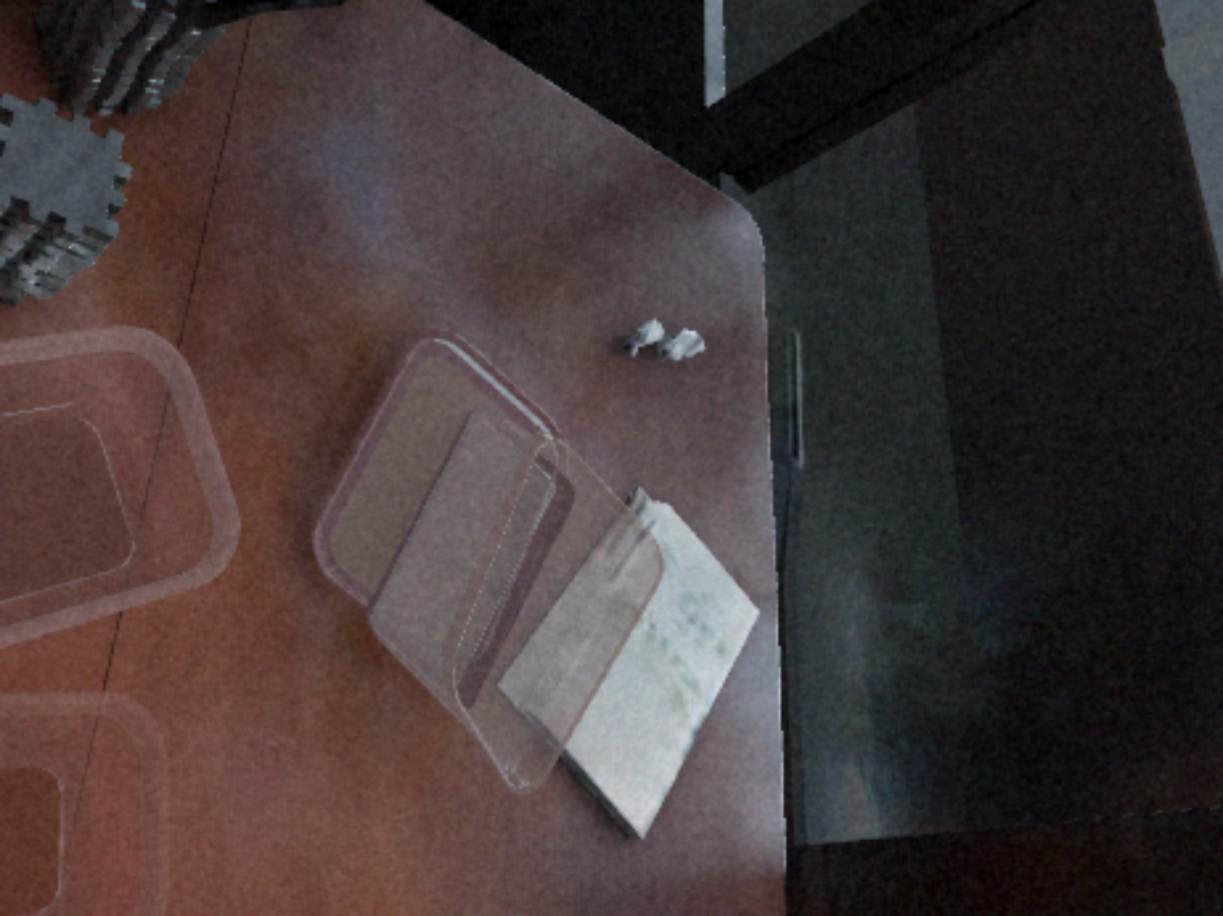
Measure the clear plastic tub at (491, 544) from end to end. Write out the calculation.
Real span: about 12.5 cm
Edge pixels: (403, 537), (616, 661)
Span in pixels = sqrt((616 - 403)^2 + (661 - 537)^2) = 246 px
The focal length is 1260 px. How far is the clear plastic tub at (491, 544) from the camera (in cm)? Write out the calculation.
Distance from the camera = focal length * real span / span in pixels = 1260 * 12.5 / 246 = 64.0 cm
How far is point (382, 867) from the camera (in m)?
0.580
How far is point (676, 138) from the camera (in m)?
1.414
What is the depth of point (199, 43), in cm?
58.0
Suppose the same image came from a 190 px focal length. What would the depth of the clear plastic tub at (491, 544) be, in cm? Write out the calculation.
Distance from the camera = focal length * real span / span in pixels = 190 * 12.5 / 246 = 9.7 cm
